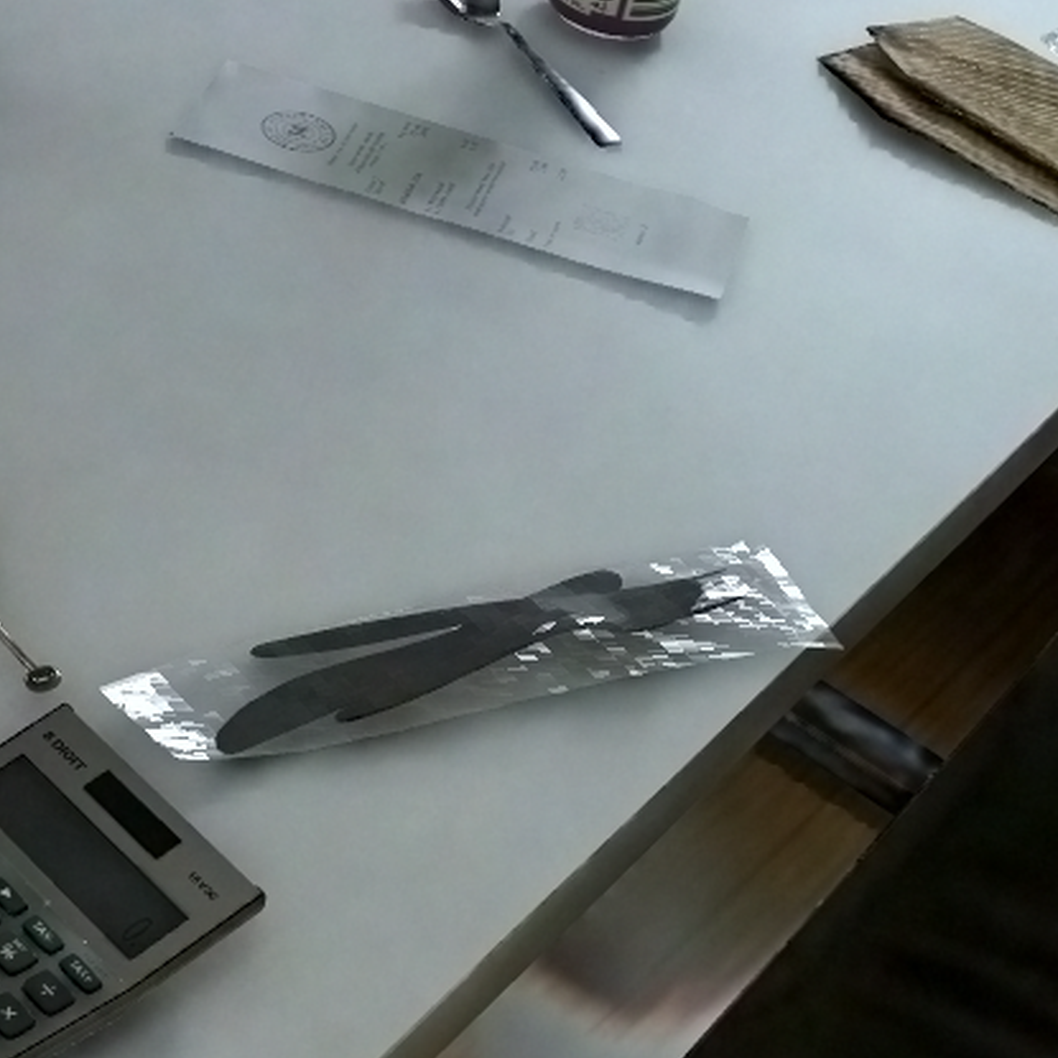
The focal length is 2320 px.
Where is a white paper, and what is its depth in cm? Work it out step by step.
Location: (342, 133)
Edge pixels: (197, 99), (733, 258)
Size in the image = √((733 − 197)² + (258 − 99)²) = 559 px
True size ≈ 24.7 cm
Depth = focal length × true size / size in the image = 2320 × 24.7 / 559 = 102.5 cm
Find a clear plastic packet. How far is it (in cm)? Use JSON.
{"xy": [689, 615], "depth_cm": 80.8}
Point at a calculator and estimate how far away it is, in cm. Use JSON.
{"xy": [100, 896], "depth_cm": 68.5}
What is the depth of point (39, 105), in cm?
101.7
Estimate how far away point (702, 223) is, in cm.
101.6
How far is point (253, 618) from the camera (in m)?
0.803
